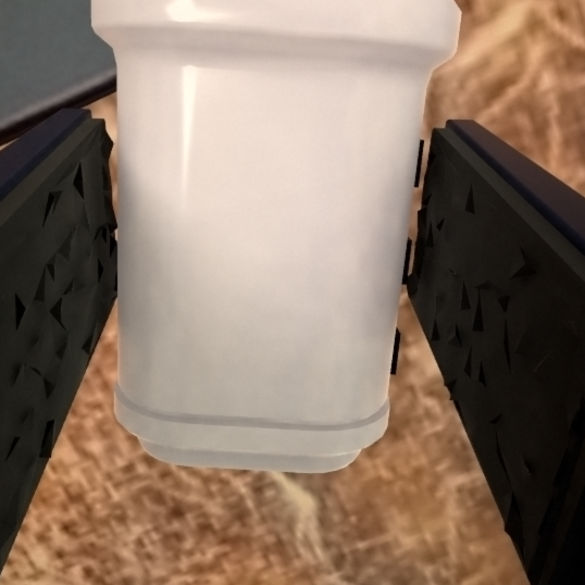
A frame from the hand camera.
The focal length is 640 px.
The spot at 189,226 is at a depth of 7.2 cm.
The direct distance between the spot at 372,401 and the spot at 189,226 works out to 3.2 cm.
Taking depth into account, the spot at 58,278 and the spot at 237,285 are 2.0 cm apart.
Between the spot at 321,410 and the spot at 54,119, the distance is 4.8 cm.
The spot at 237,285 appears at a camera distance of 7.4 cm.
